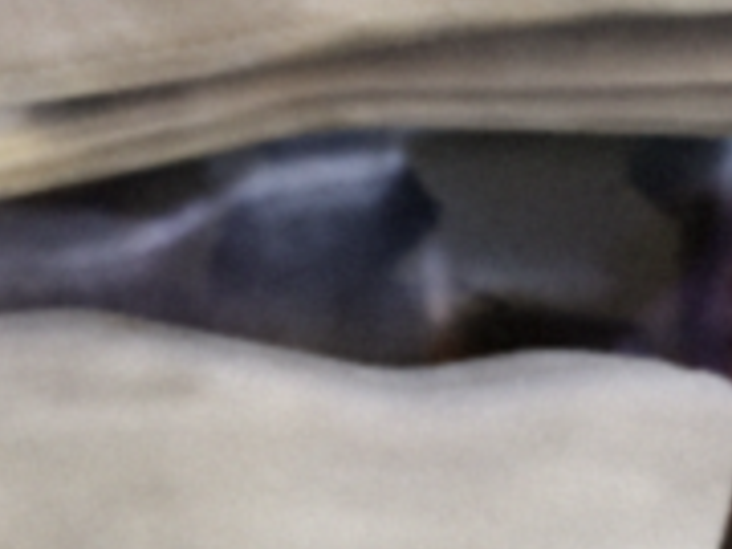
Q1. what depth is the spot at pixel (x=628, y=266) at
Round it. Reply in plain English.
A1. Roughly 8 inches.

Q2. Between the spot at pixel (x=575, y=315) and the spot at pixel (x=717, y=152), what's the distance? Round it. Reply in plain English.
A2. Looks like 2 inches.

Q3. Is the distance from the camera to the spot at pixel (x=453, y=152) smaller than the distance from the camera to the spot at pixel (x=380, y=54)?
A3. No

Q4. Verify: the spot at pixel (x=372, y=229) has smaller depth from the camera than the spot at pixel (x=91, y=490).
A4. No

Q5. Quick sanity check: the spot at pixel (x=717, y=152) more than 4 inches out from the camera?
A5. Yes

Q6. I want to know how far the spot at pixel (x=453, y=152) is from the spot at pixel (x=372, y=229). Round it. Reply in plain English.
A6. Straight line: 1 inch.

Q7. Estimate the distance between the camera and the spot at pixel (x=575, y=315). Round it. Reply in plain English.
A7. The camera is 8 inches from the spot at pixel (x=575, y=315).

